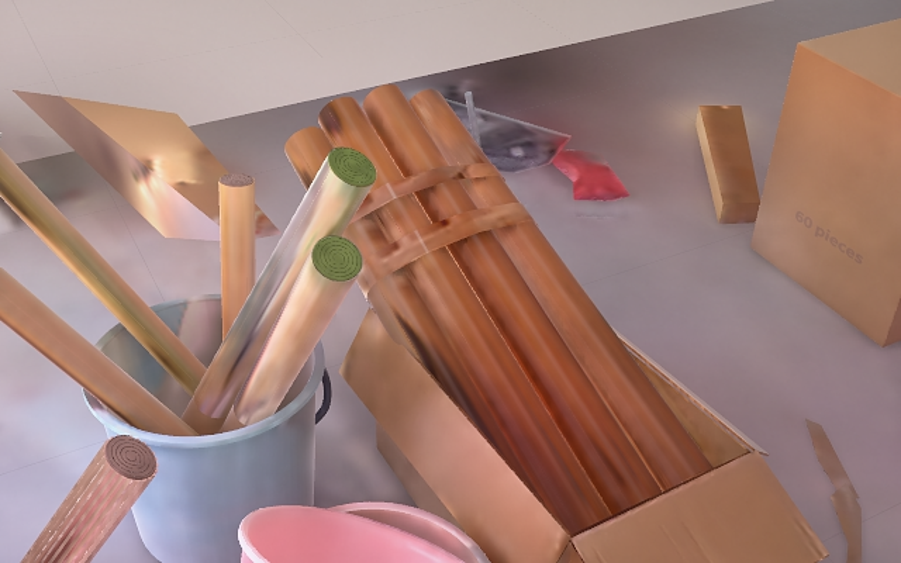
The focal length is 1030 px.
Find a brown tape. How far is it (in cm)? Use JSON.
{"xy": [829, 465], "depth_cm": 190.8}
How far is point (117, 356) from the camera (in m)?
1.672
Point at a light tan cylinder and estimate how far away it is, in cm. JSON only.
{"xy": [313, 308], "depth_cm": 122.0}
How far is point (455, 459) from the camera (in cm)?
150.5
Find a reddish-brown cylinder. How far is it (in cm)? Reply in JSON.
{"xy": [83, 515], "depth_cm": 82.1}
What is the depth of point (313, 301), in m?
1.207
